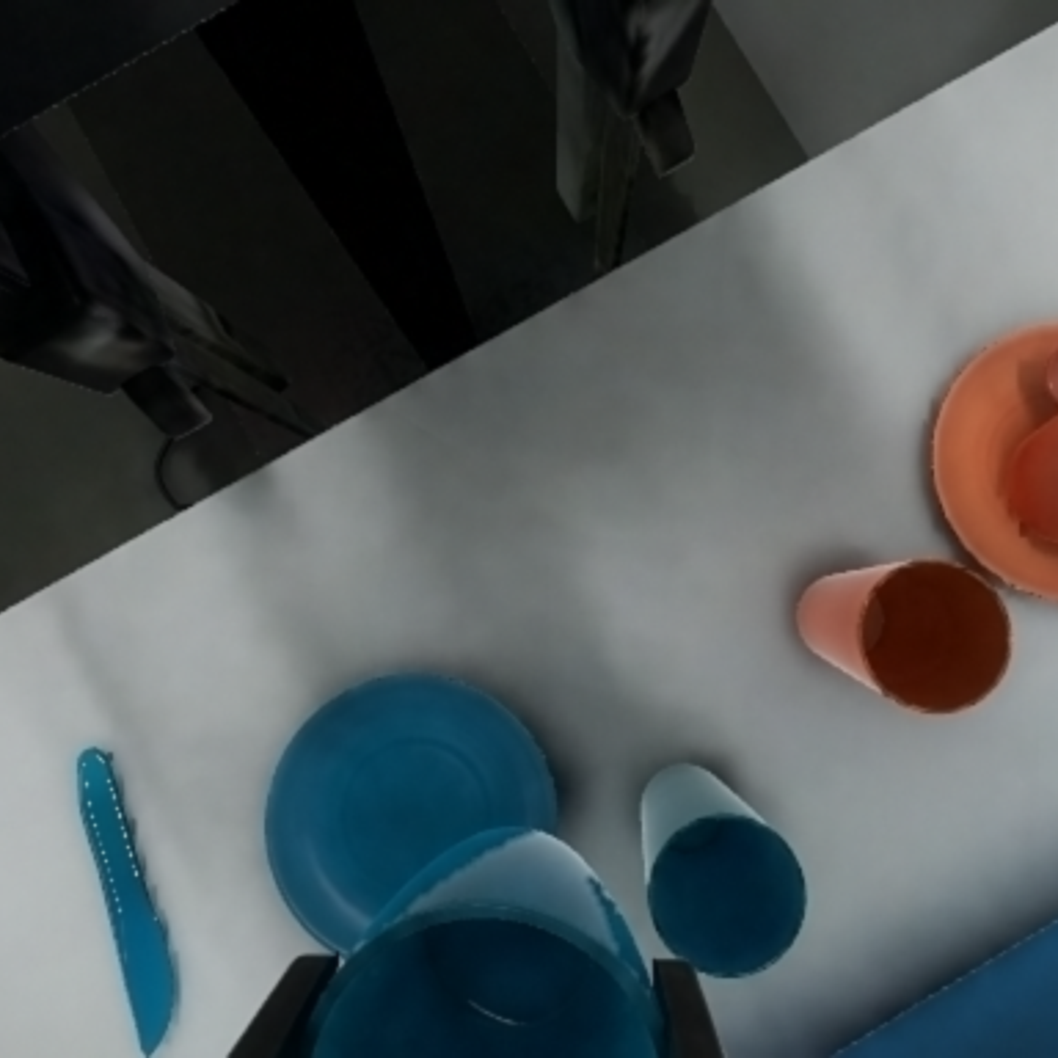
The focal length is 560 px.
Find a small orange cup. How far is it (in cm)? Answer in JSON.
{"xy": [899, 615], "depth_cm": 19.2}
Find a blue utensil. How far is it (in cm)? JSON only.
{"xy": [150, 951], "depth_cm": 19.4}
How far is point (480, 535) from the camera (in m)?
0.206
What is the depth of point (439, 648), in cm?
20.3
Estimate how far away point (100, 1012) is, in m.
0.196
